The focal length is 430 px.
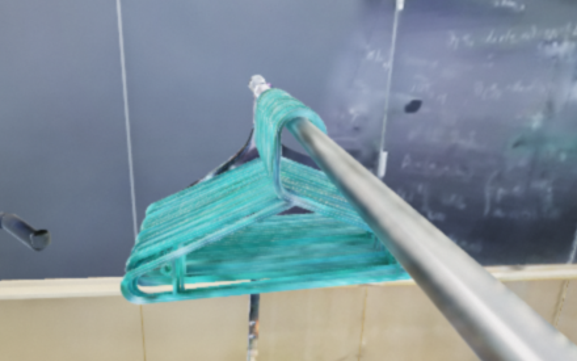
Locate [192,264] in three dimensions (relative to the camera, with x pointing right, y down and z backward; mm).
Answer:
(-134, 117, -593)

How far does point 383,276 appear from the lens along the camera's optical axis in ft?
1.91

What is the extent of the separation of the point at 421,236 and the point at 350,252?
457mm

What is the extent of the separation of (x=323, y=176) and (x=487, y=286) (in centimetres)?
57.4

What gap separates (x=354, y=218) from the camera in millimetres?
550

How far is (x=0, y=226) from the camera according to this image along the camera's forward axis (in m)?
0.77

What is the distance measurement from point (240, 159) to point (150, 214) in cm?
23.4

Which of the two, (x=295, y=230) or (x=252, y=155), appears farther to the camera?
(x=252, y=155)

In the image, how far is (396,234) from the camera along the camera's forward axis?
0.21m

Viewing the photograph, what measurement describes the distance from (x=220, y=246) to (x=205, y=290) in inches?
4.74

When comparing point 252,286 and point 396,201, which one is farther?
point 252,286

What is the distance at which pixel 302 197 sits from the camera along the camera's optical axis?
534 millimetres

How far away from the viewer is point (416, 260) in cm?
18.7

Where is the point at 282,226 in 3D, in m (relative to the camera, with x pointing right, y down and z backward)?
(-0.010, 0.078, -0.726)

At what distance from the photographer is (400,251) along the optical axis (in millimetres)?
201

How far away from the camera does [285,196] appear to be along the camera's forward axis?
1.676 ft

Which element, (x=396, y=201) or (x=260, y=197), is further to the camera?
(x=260, y=197)
